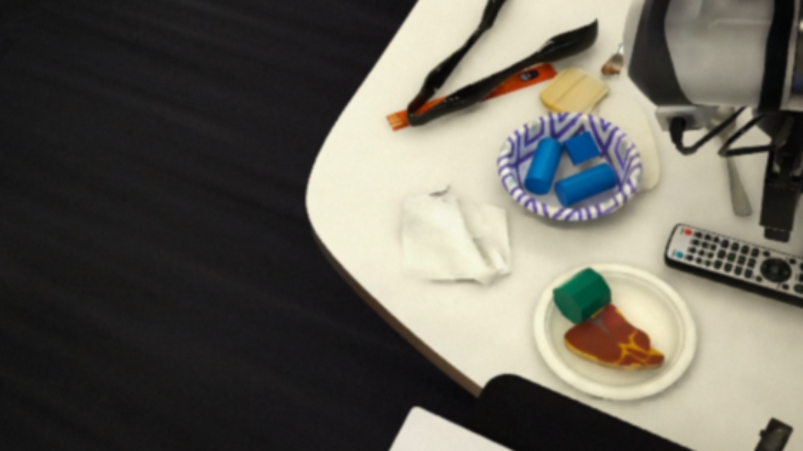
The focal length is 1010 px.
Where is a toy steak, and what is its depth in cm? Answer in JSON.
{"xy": [609, 338], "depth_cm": 96.4}
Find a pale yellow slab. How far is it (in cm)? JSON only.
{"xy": [575, 86], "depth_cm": 119.7}
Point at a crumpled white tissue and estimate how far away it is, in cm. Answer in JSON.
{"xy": [457, 237], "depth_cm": 104.6}
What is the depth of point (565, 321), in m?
1.00
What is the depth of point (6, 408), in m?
1.86
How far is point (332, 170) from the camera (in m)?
1.16
